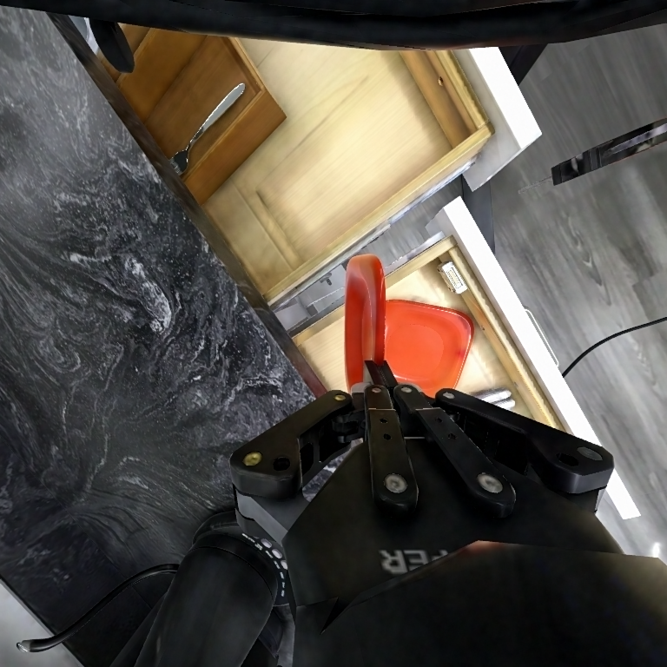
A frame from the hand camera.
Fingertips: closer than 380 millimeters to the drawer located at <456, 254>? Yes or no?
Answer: Yes
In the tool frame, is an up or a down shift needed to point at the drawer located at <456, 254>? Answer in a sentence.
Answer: For pointing at the drawer located at <456, 254>, the required vertical shift in the tool frame is up.
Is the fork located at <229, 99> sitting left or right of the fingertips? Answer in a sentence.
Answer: From the hand's current position, the fork is to the left.
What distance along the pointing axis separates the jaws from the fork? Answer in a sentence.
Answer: The approach depth from the fingertips to the fork is about 296 millimeters.
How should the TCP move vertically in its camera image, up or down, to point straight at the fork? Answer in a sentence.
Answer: In my own camera frame, to point at the fork I have to go up.
